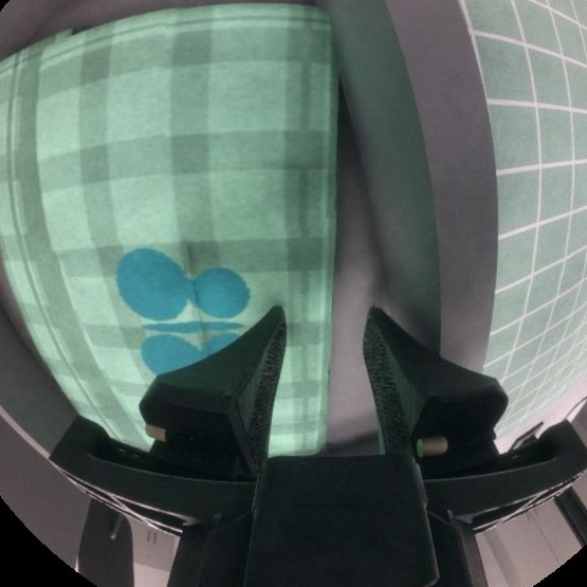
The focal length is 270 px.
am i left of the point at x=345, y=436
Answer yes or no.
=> yes
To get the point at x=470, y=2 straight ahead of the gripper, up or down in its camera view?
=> up
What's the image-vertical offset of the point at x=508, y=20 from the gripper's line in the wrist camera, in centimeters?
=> up: 16.6 centimeters
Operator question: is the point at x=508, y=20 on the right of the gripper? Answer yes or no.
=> yes
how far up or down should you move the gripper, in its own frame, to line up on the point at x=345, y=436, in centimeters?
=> down: 12.3 centimeters
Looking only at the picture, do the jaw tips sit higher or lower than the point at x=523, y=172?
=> lower
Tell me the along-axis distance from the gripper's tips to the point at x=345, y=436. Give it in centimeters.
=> 1.9 centimeters
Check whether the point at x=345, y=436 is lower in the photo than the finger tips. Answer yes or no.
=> yes
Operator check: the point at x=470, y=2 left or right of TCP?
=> right
